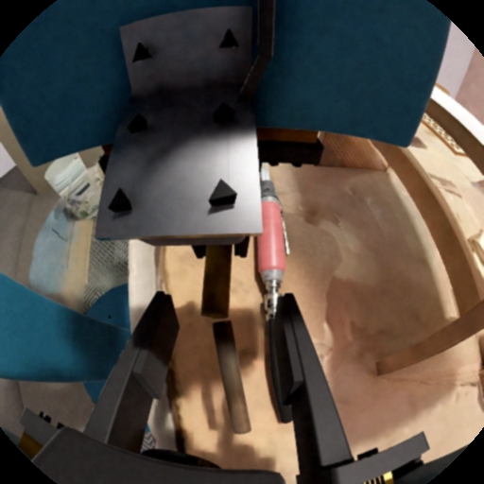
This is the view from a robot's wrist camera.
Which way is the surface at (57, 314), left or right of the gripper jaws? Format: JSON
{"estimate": "left"}
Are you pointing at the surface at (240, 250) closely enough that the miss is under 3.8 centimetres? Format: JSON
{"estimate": true}
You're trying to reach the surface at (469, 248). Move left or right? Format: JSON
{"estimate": "right"}
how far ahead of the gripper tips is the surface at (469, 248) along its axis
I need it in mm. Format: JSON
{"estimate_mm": 36}
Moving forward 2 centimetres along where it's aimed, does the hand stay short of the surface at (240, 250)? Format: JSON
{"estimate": true}
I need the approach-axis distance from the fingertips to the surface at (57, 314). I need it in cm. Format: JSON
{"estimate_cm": 9.5}
